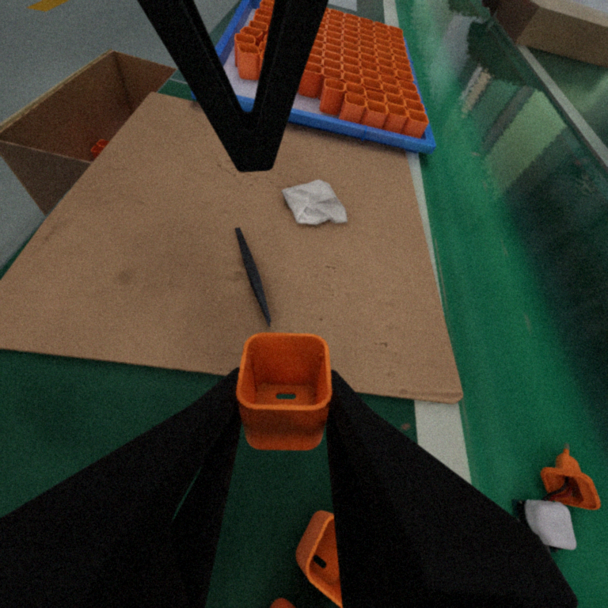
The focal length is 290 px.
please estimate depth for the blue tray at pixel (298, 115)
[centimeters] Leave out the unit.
40.6

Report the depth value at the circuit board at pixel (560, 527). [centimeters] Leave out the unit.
19.6

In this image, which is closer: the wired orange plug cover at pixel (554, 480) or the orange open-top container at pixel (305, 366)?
orange open-top container

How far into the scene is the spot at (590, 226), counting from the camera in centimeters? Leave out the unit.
45.4

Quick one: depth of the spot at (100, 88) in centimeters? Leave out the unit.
87.4

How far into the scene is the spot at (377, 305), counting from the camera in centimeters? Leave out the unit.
28.2

